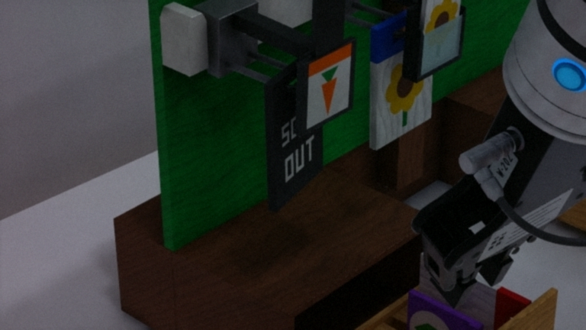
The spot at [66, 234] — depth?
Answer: 0.892 meters, roughly.
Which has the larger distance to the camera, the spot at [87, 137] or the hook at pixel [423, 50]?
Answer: Looks like the spot at [87, 137].
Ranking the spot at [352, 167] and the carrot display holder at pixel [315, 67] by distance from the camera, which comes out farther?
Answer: The spot at [352, 167], it's more distant.
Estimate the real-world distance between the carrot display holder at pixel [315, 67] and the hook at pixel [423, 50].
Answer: Roughly 0.077 meters.
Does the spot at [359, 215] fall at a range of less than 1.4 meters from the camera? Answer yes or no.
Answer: Yes.
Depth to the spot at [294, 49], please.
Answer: Roughly 0.663 meters from the viewpoint.
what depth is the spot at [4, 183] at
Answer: I'd estimate 0.933 meters.
